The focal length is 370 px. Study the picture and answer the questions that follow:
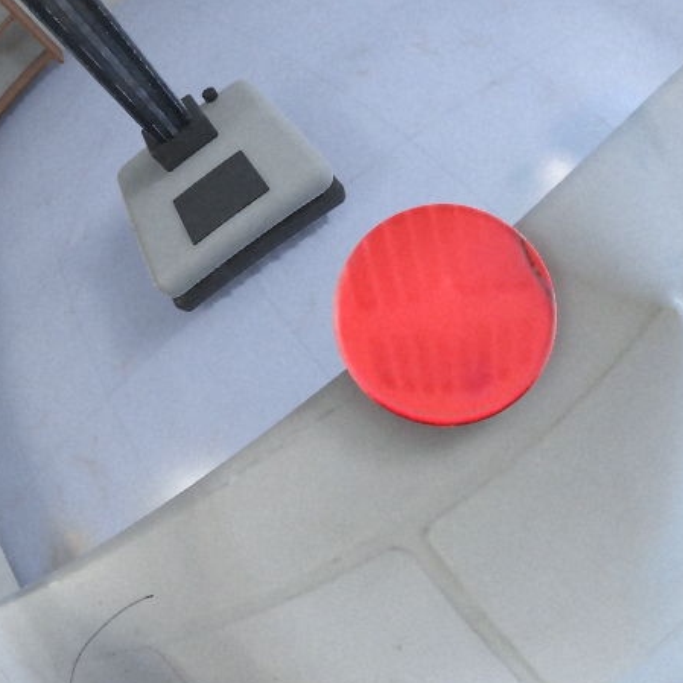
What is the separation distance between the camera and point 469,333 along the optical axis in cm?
7.4

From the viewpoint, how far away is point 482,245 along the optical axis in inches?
2.99

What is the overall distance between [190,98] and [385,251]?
0.91 metres

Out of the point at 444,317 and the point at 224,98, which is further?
the point at 224,98

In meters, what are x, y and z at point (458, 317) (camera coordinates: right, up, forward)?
(0.025, 0.005, 0.075)

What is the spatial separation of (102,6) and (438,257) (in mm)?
728

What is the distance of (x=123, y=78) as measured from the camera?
0.48 m

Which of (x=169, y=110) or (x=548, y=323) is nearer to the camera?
(x=548, y=323)

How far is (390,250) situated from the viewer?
0.265ft

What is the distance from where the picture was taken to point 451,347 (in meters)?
0.07

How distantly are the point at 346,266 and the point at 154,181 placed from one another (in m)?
0.91

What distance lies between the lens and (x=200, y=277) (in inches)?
29.59

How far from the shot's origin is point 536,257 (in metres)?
0.07

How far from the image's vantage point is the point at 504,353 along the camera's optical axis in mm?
72

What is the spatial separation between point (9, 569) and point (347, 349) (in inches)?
75.20

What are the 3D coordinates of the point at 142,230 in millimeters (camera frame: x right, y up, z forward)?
(-469, 255, 744)

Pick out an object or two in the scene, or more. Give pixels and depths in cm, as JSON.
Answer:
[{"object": "round red disc", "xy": [441, 326], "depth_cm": 7.6}]

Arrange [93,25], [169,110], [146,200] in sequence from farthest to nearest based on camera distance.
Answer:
[146,200] > [169,110] > [93,25]
